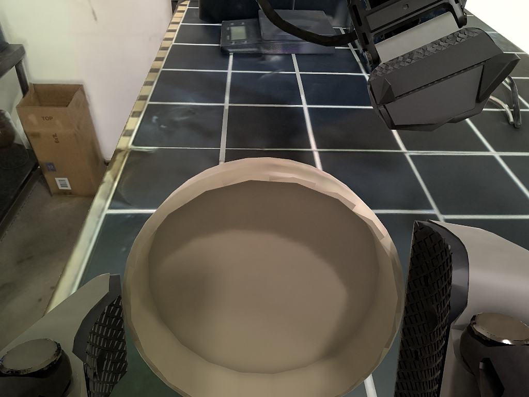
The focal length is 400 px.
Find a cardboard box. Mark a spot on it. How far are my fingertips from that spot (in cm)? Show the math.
Where the fingertips would meet: pixel (263, 287), depth ≈ 11.4 cm
Cardboard box: pixel (64, 142), depth ≈ 160.9 cm
Forward = object depth - fingertip depth = 160.9 - 11.4 = 149.5 cm
Right of the fingertips ≈ -81.4 cm
Down from the fingertips ≈ -25.4 cm
Distance = √(forward² + right² + down²) = √(149.5² + (-81.4)² + (-25.4)²) = 172.1 cm
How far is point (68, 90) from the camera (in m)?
1.65
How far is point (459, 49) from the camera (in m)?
0.19
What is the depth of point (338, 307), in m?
0.12
